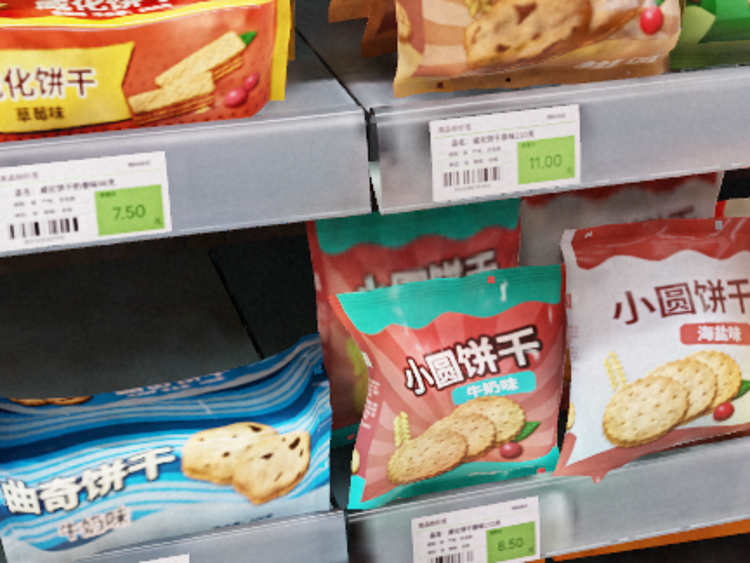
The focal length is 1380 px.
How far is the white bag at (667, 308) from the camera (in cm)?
82.7
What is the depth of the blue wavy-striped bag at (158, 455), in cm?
79.9
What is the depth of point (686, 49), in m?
0.711
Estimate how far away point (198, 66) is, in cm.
64.3
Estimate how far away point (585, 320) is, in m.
0.798
